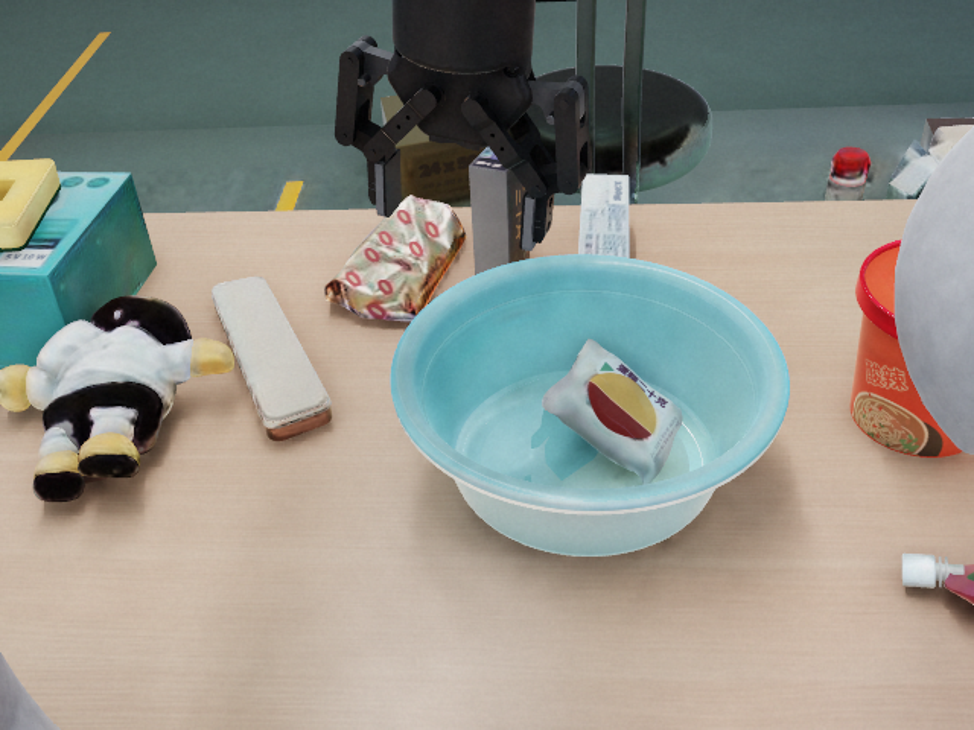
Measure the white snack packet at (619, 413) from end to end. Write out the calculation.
Real size ≈ 8.7 cm
Edge pixels: (567, 373), (669, 451)
Size in pixels = √((669 − 567)² + (451 − 373)²) = 128 px
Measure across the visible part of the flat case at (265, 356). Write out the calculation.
Real size ≈ 4.8 cm
Edge pixels: (239, 367), (299, 343)
Size in pixels = √((299 − 239)² + (367 − 343)²) = 65 px
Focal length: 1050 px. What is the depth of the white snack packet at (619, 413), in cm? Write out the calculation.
Depth = focal length × real size ÷ size in pixels = 1050 × 8.7 ÷ 128 = 71.4 cm
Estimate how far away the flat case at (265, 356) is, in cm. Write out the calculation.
Depth = focal length × real size ÷ size in pixels = 1050 × 4.8 ÷ 65 = 77.5 cm
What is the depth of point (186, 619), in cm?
62.2
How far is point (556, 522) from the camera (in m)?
0.61
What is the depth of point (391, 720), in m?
0.56
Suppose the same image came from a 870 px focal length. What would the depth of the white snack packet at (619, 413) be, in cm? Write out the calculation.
Depth = focal length × real size ÷ size in pixels = 870 × 8.7 ÷ 128 = 59.1 cm
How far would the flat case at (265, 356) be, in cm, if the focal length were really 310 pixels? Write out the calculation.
Depth = focal length × real size ÷ size in pixels = 310 × 4.8 ÷ 65 = 22.9 cm
